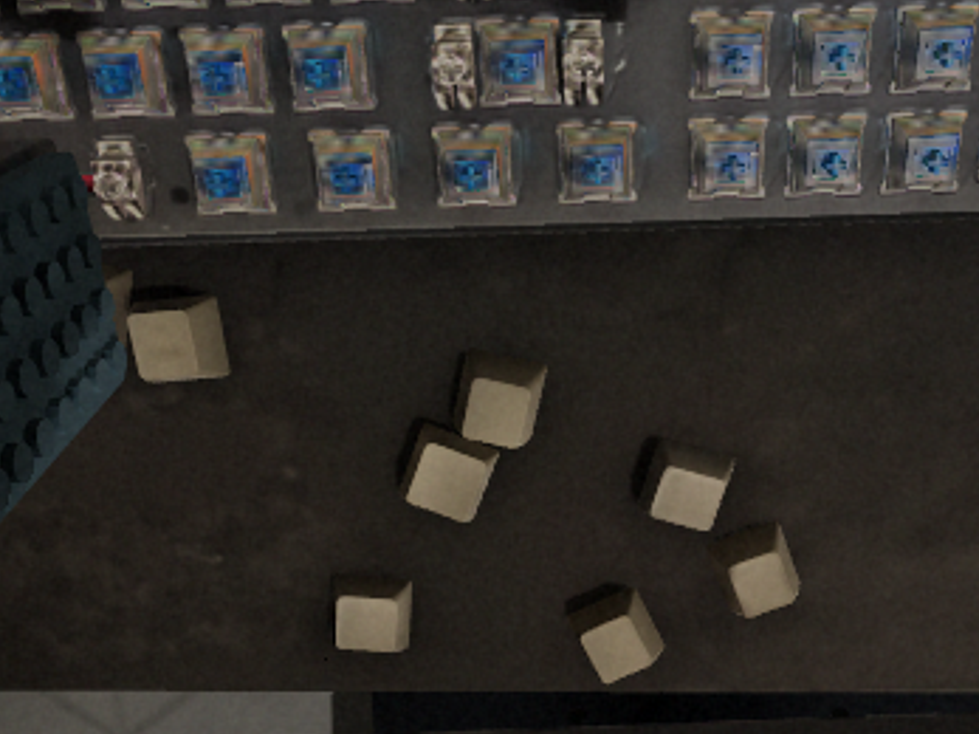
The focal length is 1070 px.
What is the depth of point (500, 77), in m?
0.199
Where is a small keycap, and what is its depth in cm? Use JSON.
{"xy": [765, 580], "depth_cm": 24.8}
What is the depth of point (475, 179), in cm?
20.4
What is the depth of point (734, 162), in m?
0.203
